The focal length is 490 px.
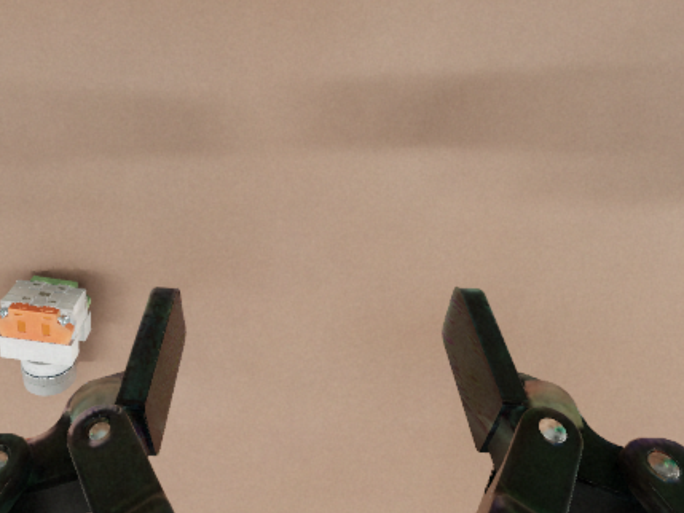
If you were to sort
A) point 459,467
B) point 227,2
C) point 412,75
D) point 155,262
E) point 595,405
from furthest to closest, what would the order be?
1. point 459,467
2. point 595,405
3. point 155,262
4. point 412,75
5. point 227,2

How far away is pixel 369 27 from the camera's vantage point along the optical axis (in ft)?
0.663

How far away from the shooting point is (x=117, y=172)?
0.223 m

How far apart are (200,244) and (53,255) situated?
0.257ft

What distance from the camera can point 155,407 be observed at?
4.42 inches

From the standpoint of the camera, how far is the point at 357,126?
0.224 metres

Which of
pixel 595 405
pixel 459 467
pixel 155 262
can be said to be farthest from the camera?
pixel 459 467

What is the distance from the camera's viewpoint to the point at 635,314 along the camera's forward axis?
301 mm

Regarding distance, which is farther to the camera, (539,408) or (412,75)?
(412,75)

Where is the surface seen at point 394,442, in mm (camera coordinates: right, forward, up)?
(33, 344, -124)

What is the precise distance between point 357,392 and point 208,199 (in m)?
0.158

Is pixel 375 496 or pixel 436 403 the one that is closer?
pixel 436 403

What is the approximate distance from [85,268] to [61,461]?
178mm

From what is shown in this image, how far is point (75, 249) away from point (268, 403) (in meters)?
0.152

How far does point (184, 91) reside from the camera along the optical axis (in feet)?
0.679

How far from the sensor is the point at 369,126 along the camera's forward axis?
22.5cm

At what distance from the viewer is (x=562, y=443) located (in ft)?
0.340

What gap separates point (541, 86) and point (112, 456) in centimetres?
21.8

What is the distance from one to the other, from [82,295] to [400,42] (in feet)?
0.654

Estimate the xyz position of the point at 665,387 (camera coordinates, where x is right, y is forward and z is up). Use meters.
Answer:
(0.198, 0.336, -0.081)

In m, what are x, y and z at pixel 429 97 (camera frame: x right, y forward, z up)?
(0.038, 0.221, 0.071)

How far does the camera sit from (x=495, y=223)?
25.9 centimetres

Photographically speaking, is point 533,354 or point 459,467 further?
point 459,467
